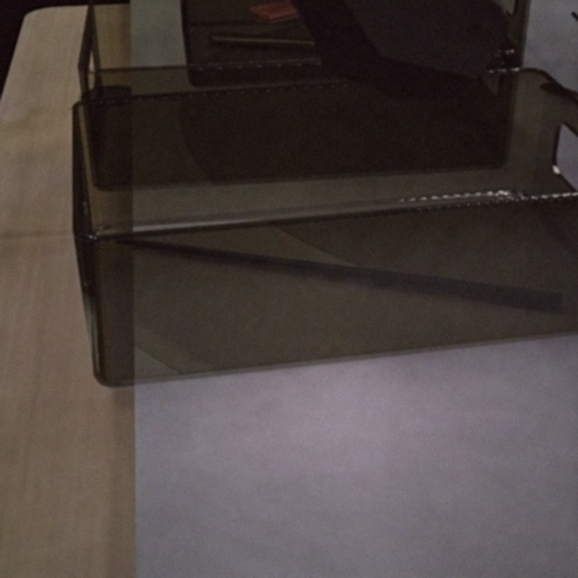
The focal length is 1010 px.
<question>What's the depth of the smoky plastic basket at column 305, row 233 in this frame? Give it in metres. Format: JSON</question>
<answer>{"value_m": 0.417}</answer>
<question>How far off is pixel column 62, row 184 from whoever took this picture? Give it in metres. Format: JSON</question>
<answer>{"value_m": 0.663}</answer>
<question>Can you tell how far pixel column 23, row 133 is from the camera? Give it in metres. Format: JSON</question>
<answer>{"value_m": 0.735}</answer>
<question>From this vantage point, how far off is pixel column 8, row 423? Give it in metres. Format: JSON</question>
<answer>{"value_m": 0.457}</answer>
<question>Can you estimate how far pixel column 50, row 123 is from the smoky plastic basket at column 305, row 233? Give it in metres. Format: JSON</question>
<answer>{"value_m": 0.394}</answer>
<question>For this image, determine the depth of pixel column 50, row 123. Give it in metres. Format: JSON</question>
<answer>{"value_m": 0.751}</answer>
